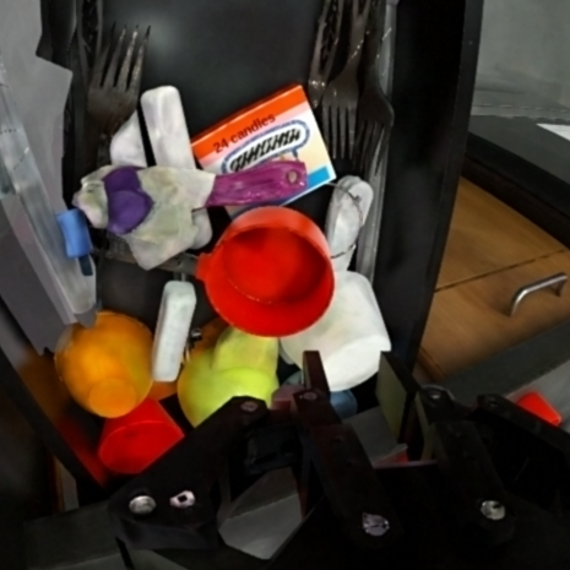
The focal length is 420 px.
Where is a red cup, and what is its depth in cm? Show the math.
Position in the image: (293, 278)
Endpoints: (214, 307), (325, 240)
Apparent span = sqrt((325 - 214)^2 + (307 - 240)^2) = 130 px
Physical span: about 7.6 cm
Depth = focal length * physical span / apparent span = 420 * 7.6 / 130 = 24.6 cm
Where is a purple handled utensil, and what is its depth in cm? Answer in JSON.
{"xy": [186, 194], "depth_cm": 20.5}
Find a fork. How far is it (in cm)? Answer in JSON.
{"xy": [346, 90], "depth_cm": 22.5}
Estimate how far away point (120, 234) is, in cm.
18.7
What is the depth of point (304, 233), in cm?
21.5
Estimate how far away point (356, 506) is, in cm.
7.7
